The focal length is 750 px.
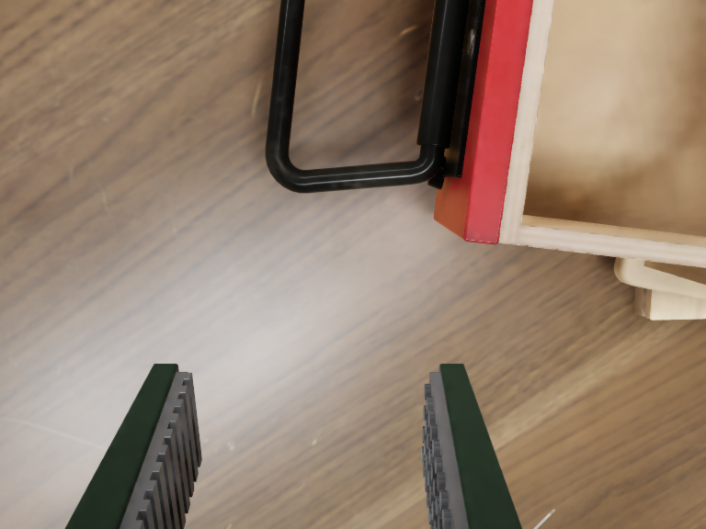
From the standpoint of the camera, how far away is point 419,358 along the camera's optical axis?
0.312m

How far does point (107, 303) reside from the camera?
0.290m

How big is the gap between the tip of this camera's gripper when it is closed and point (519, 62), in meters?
0.109

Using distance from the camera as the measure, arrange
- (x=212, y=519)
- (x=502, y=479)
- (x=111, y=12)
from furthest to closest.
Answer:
1. (x=212, y=519)
2. (x=111, y=12)
3. (x=502, y=479)

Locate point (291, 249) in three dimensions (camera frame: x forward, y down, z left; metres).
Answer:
(0.297, -0.006, 0.024)

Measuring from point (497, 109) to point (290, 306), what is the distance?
0.434 feet

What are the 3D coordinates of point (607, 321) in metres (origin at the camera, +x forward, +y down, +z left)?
(0.321, 0.024, -0.108)

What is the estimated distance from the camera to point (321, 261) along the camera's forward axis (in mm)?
300

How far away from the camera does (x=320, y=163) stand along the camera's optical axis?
0.294 meters

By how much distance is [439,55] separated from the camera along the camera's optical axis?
23.9cm

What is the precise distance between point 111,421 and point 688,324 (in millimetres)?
245

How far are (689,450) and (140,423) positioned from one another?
28.4cm

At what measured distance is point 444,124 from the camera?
242 mm

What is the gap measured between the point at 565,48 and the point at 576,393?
14.4cm

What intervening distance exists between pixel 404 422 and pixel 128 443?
202 mm

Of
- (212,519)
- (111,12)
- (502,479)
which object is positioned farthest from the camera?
(212,519)

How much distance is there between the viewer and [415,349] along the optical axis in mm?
311

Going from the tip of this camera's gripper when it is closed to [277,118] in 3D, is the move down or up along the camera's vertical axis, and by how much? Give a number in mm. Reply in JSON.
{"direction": "up", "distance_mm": 78}

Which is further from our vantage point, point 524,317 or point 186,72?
point 524,317

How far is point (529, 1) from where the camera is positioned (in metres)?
0.196

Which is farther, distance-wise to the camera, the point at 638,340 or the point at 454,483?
the point at 638,340

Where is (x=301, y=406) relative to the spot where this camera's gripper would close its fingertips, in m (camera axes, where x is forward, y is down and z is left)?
(0.157, 0.028, 0.013)

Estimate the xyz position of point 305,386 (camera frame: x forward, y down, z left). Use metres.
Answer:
(0.306, 0.049, 0.019)

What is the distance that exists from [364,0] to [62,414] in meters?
0.198

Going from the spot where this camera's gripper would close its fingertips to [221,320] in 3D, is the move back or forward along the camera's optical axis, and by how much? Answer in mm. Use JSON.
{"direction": "forward", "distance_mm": 147}

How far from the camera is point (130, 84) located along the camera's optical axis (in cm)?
27.9

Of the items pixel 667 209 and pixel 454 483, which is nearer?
pixel 454 483
